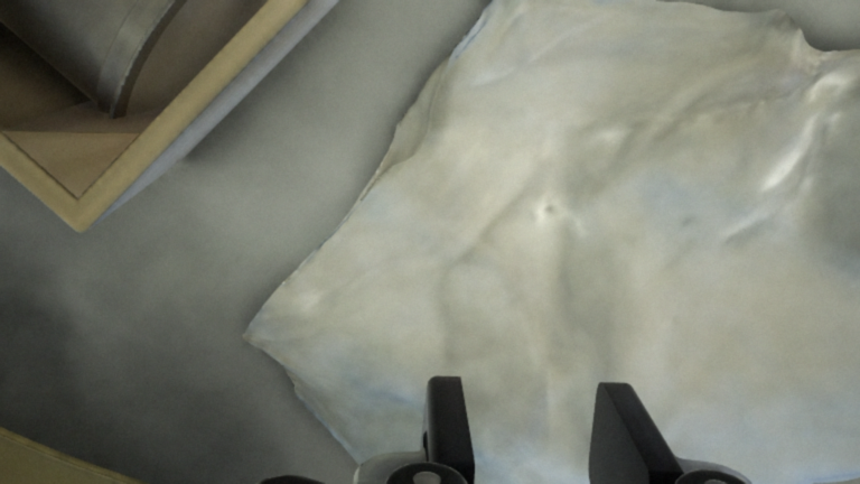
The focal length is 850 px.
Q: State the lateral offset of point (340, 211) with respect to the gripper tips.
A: Left by 1.5 in.
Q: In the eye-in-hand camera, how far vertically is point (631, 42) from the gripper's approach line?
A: Up by 2.8 in.
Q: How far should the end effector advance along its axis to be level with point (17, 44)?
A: 0.5 in.
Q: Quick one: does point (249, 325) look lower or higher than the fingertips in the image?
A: Higher.
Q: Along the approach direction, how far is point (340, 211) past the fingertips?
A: 1.6 in.
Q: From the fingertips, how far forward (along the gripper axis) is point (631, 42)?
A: 1.5 in.
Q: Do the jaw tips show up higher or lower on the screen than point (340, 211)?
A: Lower.
